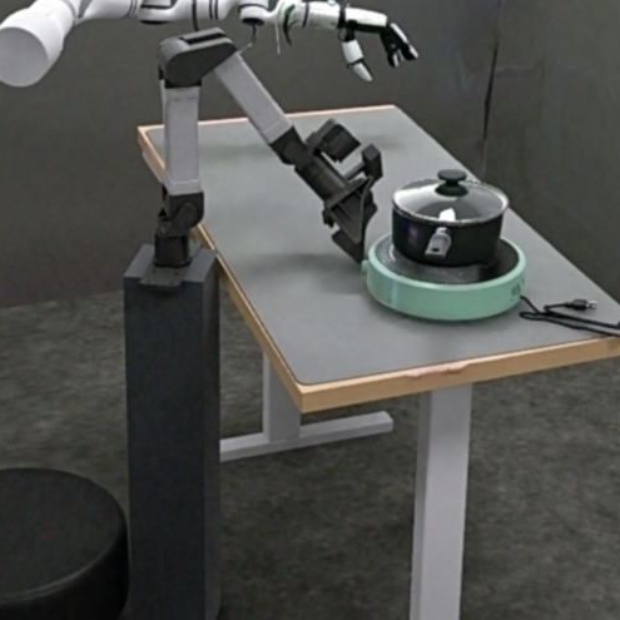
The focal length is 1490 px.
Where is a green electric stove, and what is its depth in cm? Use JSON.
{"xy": [400, 288], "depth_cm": 245.6}
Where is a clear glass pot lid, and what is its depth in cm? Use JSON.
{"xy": [454, 198], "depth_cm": 250.7}
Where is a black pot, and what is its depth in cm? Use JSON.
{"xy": [452, 243], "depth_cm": 246.7}
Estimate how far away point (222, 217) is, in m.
2.85
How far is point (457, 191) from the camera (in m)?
2.52
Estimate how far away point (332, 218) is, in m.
2.58
